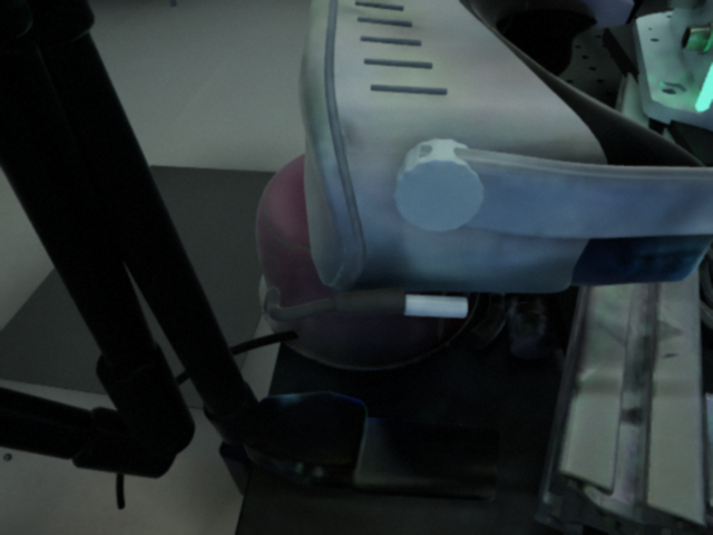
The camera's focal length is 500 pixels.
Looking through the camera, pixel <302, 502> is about 19.7 cm away.
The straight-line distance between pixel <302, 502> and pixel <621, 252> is 14.7 cm.
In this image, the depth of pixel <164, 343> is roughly 115.5 cm.
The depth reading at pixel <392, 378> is 23.6 cm.
